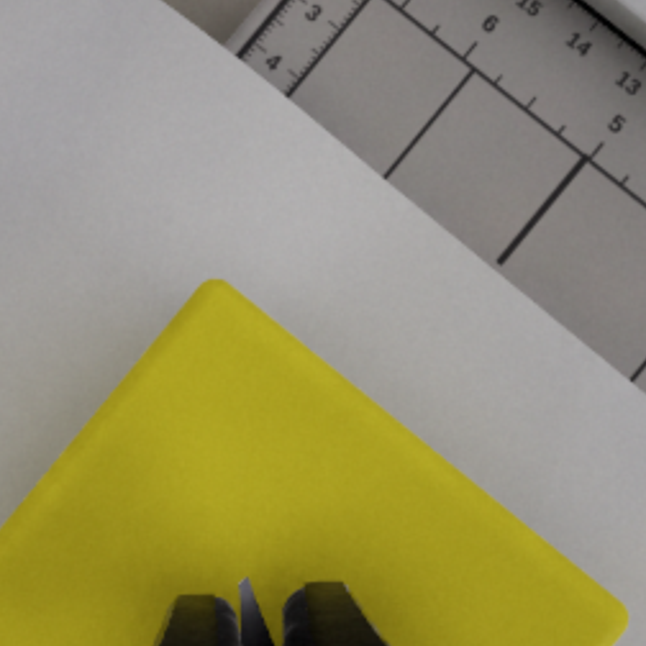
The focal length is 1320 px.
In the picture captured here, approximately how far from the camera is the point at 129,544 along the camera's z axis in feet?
0.466

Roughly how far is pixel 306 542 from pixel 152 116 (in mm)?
93

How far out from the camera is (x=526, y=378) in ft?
0.693

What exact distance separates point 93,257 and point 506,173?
67mm

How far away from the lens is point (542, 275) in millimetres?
215

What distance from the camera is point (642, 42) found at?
21.9 centimetres

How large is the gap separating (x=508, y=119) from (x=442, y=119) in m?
0.011

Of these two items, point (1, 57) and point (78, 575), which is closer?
point (78, 575)

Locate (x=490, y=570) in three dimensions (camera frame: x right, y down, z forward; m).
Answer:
(0.018, 0.027, 0.145)

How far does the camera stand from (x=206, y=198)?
21.0 cm

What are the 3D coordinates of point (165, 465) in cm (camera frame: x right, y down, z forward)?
(-1.7, 1.6, 14.3)

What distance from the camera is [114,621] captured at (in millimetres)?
141

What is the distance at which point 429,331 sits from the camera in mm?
211

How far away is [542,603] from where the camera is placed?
0.475ft

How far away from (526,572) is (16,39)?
0.127 metres

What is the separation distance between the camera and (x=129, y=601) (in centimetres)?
14.1

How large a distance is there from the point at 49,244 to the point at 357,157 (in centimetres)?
5.1

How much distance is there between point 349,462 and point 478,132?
0.088 meters

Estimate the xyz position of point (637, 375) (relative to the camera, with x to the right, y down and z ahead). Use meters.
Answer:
(0.049, 0.009, 0.214)
